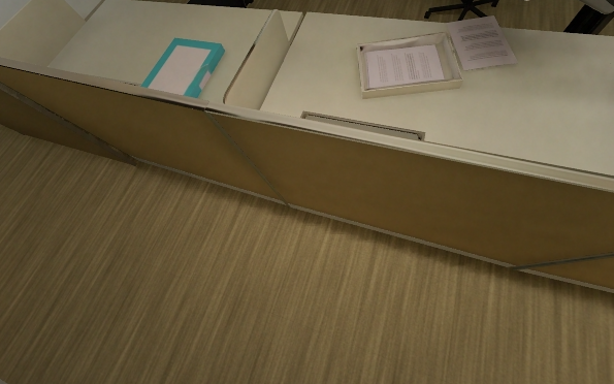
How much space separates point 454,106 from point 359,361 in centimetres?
139.0

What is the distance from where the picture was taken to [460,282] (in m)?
1.512

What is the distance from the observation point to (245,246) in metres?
1.831

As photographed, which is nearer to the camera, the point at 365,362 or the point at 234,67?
the point at 234,67

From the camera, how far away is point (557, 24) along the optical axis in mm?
2021

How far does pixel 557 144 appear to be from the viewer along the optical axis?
859 millimetres

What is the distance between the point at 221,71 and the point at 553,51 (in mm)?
1456

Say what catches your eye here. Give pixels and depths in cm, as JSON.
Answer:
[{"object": "grey rectangular panel", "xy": [420, 135], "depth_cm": 96.5}]

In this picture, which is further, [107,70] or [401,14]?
[401,14]

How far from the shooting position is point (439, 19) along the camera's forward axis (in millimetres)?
2265

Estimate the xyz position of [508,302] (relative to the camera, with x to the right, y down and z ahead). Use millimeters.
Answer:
(1127, 617, 1434)

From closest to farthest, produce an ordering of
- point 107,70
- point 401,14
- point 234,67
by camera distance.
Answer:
1. point 234,67
2. point 107,70
3. point 401,14

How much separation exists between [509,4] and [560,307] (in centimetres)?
248.7

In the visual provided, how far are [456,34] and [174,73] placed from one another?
1319mm

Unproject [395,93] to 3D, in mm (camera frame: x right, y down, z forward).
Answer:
(367, -406, 1035)

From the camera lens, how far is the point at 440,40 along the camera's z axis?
1.091m

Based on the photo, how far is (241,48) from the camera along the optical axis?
4.319 ft

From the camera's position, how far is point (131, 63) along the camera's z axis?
1.424 metres
